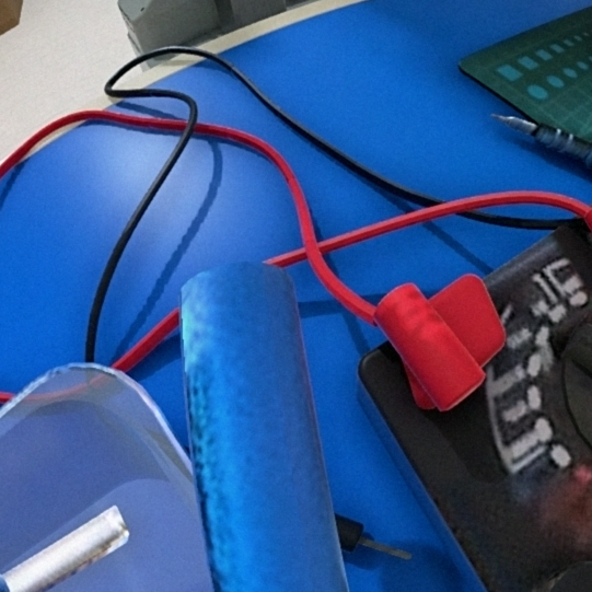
Can you estimate how far the surface at column 352, row 535 is from the red multimeter plug located at column 455, row 349?
approx. 5.1 cm

Of the two, the red multimeter plug located at column 455, row 349 and the surface at column 585, row 116, which is closest to the camera?
the red multimeter plug located at column 455, row 349

The surface at column 557, row 366 is how far from the camera?
approx. 8.0 cm

Calculate the distance from the surface at column 480, row 425 to the surface at column 585, row 116.
approx. 13.9 cm

Along the viewing direction, how far away is the surface at column 408, row 555?
approx. 8.8 cm

Depth reading at the surface at column 557, row 148?
approx. 13.0 cm

Along the viewing direction, how far away is the surface at column 480, row 425?
approx. 7.7 cm

